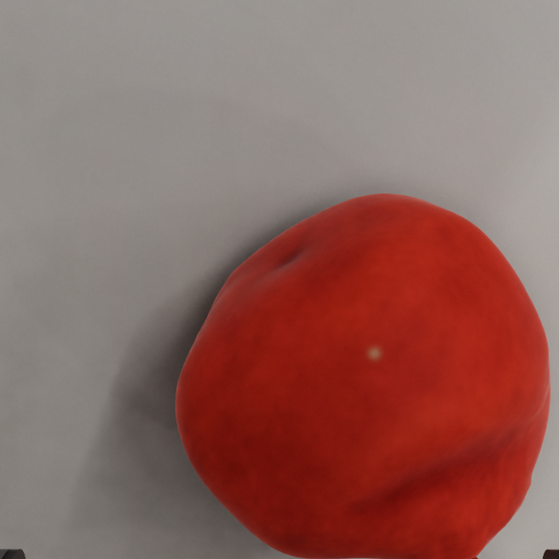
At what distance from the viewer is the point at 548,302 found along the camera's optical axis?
23.9cm

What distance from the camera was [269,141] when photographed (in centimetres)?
23.2

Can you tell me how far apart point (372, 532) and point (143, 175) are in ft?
0.35

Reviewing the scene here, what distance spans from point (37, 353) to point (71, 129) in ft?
0.19

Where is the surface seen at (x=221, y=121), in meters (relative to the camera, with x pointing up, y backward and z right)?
(0.040, -0.231, -0.015)

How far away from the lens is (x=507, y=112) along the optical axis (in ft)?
0.76

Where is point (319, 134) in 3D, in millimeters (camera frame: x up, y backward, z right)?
(37, -232, 10)

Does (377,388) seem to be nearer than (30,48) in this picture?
Yes

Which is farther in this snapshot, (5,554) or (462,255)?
(462,255)

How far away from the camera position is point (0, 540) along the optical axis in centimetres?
24.4

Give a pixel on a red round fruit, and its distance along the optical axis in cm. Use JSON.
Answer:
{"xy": [293, 391], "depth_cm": 16.8}

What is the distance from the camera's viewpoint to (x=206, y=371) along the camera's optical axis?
180 mm

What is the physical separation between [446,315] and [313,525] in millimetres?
49

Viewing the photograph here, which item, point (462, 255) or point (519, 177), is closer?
point (462, 255)

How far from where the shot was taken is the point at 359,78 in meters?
0.23

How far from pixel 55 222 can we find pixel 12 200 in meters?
0.01

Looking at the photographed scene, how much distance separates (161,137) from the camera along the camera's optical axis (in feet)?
0.76

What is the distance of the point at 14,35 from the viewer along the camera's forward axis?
0.744 ft
